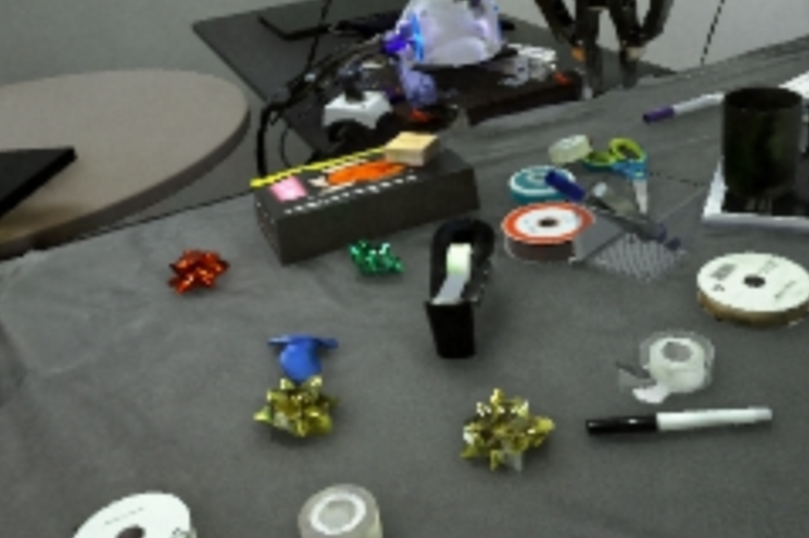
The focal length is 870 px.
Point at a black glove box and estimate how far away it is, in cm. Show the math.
Location: (286, 201)
Opposite edges: (257, 226), (470, 165)
Apparent size = √((470 − 257)² + (226 − 165)²) = 222 px
Real size ≈ 26.0 cm
Depth = focal length × real size ÷ apparent size = 870 × 26.0 ÷ 222 = 101.9 cm
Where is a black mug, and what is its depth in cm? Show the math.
Location: (773, 130)
Opposite edges: (770, 87), (770, 199)
Apparent size = 199 − 87 = 112 px
Real size ≈ 12.9 cm
Depth = focal length × real size ÷ apparent size = 870 × 12.9 ÷ 112 = 100.2 cm
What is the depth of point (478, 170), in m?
1.163
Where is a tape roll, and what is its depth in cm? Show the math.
Location: (665, 360)
Opposite edges: (616, 368), (713, 368)
Apparent size = 713 − 616 = 97 px
Real size ≈ 7.5 cm
Depth = focal length × real size ÷ apparent size = 870 × 7.5 ÷ 97 = 67.3 cm
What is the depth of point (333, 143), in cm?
130.8
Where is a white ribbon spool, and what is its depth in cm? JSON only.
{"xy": [729, 299], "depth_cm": 78.0}
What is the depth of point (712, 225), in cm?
94.8
